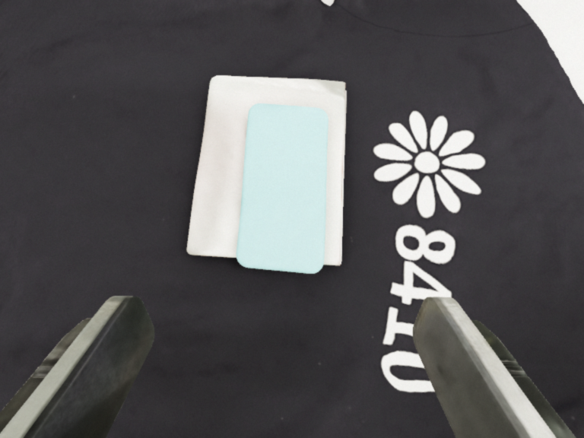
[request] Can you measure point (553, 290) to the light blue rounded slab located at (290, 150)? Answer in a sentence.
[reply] Taking depth into account, point (553, 290) and the light blue rounded slab located at (290, 150) are 27.0 cm apart.
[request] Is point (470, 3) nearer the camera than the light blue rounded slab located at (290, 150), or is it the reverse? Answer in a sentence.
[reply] Comparing point (470, 3) and the light blue rounded slab located at (290, 150), the smaller distance from the camera belongs to the light blue rounded slab located at (290, 150).
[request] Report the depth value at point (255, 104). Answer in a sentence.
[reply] Measured from the camera, point (255, 104) is 21.4 cm away.
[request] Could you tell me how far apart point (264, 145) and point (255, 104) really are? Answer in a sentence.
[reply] From point (264, 145) to point (255, 104) it is 3.9 cm.
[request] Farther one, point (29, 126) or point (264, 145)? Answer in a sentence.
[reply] In this photo, of point (29, 126) and point (264, 145), the more distant one is point (29, 126).
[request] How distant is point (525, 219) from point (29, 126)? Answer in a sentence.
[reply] Going straight from point (29, 126) to point (525, 219) covers 50.3 cm.
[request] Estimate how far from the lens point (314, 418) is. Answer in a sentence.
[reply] Point (314, 418) has a depth from the camera of 20.5 cm.
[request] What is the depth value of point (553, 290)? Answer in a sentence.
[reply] Point (553, 290) lies at roughly 22.3 cm from the camera.
